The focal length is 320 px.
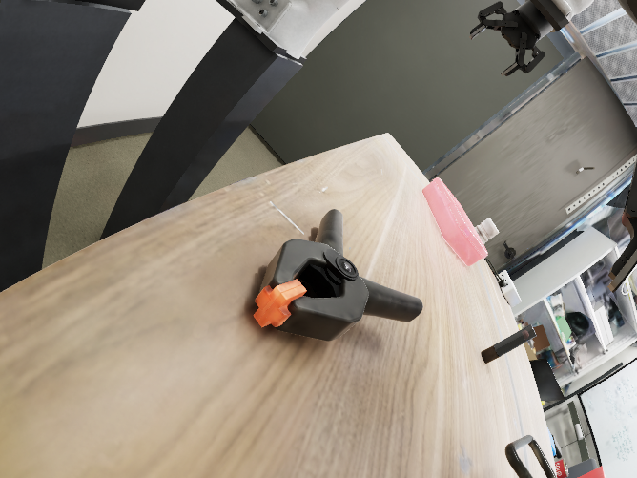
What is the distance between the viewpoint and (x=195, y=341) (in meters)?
0.107

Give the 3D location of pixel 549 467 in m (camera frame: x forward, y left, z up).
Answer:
(0.169, -0.197, -0.193)

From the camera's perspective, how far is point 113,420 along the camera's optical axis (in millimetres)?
68

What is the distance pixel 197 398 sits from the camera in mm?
93

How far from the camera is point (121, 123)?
1.200 meters

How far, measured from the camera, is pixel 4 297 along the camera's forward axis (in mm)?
60

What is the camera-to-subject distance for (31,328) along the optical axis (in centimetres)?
6.3

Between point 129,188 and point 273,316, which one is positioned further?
point 129,188

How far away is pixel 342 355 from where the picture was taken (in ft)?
0.541

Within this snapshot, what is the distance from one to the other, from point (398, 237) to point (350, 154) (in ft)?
0.472

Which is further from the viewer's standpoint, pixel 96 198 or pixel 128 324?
pixel 96 198

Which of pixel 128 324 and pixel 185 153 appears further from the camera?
pixel 185 153

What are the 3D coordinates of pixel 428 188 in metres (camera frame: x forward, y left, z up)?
(0.723, -0.263, 0.120)

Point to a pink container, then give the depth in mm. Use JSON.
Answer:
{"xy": [467, 242], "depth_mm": 596}

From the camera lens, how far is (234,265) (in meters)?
0.146

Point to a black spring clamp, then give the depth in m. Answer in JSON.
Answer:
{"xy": [345, 308], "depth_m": 0.144}

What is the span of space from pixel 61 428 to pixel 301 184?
0.748ft

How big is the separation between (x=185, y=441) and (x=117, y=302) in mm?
51

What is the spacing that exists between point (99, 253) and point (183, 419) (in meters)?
0.064
